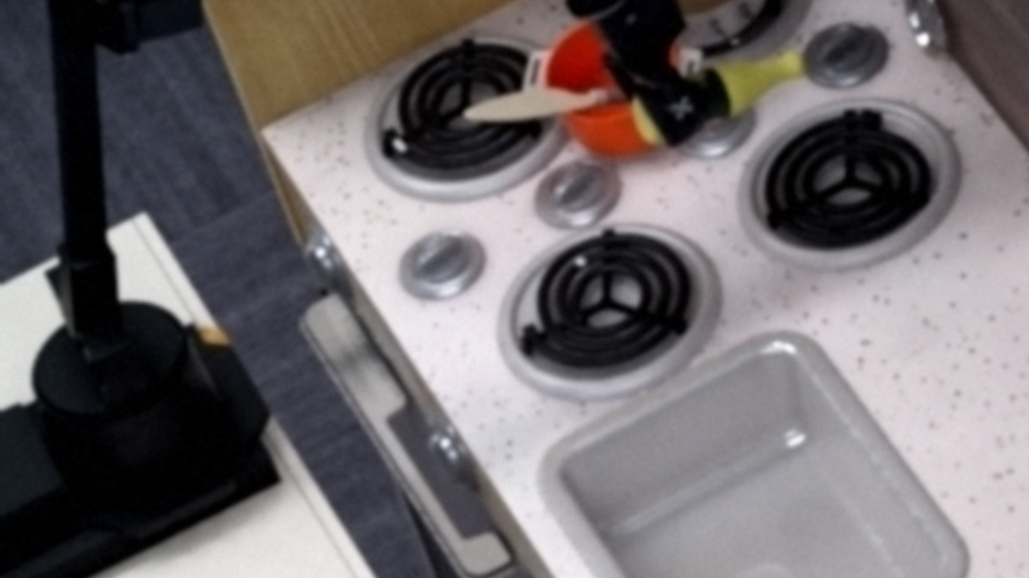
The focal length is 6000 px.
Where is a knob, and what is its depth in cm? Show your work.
Position in the image: (446, 270)
Edges: (397, 265), (484, 265)
Apparent size = 484 - 397 = 87 px
True size: about 5.5 cm
Distance from the camera = focal length * true size / apparent size = 6000 * 5.5 / 87 = 379.3 cm
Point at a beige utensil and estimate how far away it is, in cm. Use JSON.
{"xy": [517, 100], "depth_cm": 367.8}
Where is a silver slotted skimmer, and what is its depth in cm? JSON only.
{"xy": [924, 7], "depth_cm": 369.0}
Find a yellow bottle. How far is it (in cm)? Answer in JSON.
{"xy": [733, 79], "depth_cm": 358.8}
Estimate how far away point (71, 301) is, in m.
3.489
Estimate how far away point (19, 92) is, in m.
4.749
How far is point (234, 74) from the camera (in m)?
3.760
